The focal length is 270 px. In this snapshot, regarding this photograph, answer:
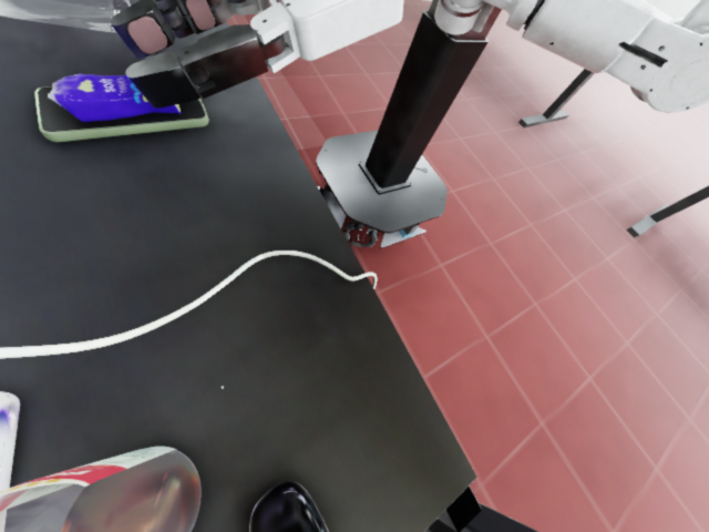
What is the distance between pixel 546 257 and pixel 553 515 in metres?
1.168

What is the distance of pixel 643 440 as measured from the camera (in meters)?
1.212

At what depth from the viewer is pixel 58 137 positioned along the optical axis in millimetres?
271

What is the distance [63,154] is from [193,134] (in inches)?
4.98

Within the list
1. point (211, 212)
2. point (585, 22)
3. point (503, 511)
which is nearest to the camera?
point (211, 212)

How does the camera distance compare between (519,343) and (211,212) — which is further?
(519,343)

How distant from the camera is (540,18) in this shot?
0.367m

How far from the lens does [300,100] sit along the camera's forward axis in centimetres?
165.6

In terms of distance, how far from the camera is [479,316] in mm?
1278

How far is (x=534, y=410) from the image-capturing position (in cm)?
113.9

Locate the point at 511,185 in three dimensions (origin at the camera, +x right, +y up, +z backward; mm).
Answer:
(1010, 528, -1818)

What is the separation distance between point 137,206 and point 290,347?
0.693ft

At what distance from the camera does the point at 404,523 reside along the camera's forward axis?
0.212 metres

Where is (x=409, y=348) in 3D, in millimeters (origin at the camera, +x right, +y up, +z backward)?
(215, -332, -1114)

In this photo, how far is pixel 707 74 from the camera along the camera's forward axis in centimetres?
36.2

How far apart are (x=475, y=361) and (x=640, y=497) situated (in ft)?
2.527

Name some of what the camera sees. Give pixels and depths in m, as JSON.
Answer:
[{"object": "phone", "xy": [193, 116], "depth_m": 0.326}]

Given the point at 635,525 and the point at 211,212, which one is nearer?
the point at 211,212
